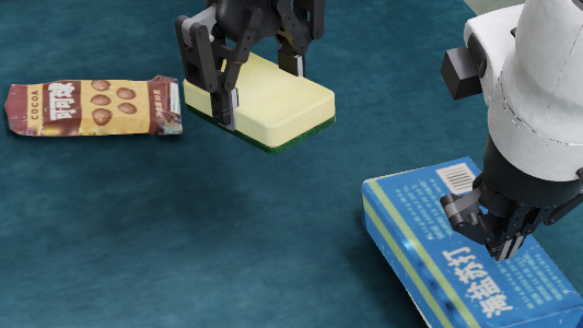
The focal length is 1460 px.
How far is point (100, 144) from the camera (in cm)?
141.4
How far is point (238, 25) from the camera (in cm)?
112.1
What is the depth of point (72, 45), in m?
1.572
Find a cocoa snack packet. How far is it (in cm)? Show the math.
Position in the image: (67, 114)
Opposite edges: (5, 108), (180, 104)
Apparent size = √((180 - 5)² + (108 - 104)²) = 175 px
True size ≈ 17.2 cm
Depth = focal length × true size / apparent size = 1460 × 17.2 / 175 = 143.5 cm
